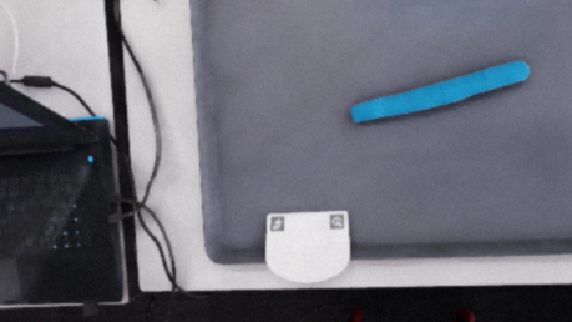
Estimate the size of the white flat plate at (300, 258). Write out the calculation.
Physical span ~ 12.0 cm
Edges: (265, 249), (349, 245)
Apparent span = sqrt((349 - 265)**2 + (249 - 245)**2) = 84 px
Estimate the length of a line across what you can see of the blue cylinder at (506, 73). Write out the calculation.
Physical span ~ 5.6 cm
Edges: (486, 79), (528, 67)
Apparent span = sqrt((528 - 486)**2 + (79 - 67)**2) = 44 px
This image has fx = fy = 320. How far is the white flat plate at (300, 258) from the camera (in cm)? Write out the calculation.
Depth = focal length * physical span / apparent span = 320 * 12.0 / 84 = 45.7 cm
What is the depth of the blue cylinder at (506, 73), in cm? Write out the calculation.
Depth = focal length * physical span / apparent span = 320 * 5.6 / 44 = 40.7 cm
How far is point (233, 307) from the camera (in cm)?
121.0
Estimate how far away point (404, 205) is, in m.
0.464
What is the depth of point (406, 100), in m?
0.441
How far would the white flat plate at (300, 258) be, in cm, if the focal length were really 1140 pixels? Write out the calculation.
Depth = focal length * physical span / apparent span = 1140 * 12.0 / 84 = 162.9 cm
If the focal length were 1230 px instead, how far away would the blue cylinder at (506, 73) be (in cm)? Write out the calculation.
Depth = focal length * physical span / apparent span = 1230 * 5.6 / 44 = 156.5 cm
